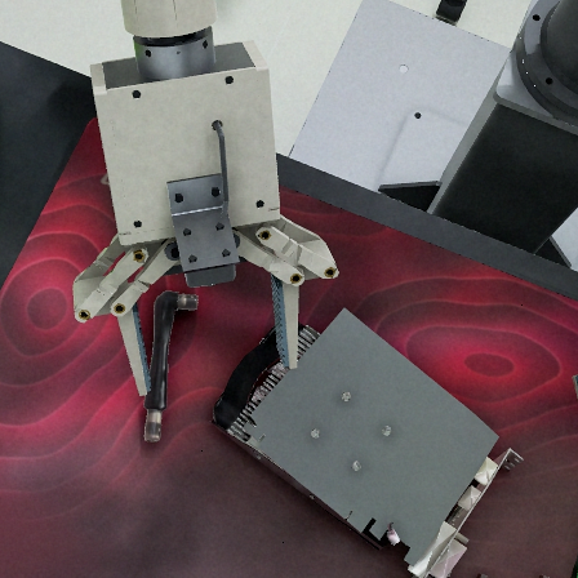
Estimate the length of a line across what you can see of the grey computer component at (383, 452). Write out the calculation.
Actual size: about 11.1 cm
Edge pixels: (335, 511), (440, 385)
Size in the image = sqrt((440 - 335)^2 + (511 - 385)^2) = 164 px
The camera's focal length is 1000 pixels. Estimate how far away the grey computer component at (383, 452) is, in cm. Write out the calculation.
Distance = focal length * actual size / size in the image = 1000 * 11.1 / 164 = 67.7 cm
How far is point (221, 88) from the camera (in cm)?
46.0
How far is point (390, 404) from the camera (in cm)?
67.1
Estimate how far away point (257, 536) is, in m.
0.676
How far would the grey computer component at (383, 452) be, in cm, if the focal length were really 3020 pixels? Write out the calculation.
Distance = focal length * actual size / size in the image = 3020 * 11.1 / 164 = 204.4 cm
